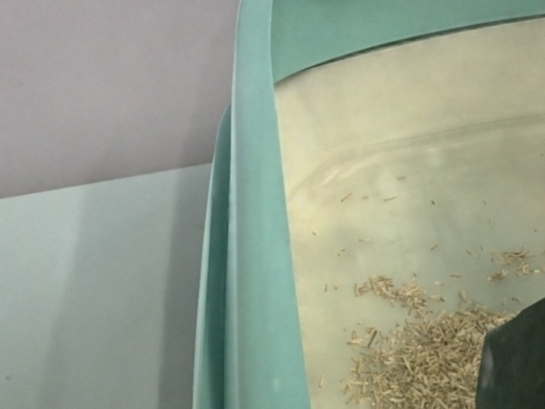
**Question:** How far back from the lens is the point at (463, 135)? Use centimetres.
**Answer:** 50.4 cm

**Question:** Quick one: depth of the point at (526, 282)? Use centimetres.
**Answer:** 40.5 cm

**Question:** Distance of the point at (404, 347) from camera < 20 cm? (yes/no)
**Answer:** no

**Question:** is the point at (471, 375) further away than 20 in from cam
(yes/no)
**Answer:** no

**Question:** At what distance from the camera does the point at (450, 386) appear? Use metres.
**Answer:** 0.354 m

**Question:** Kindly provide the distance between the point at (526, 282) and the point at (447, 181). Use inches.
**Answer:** 4.1 in

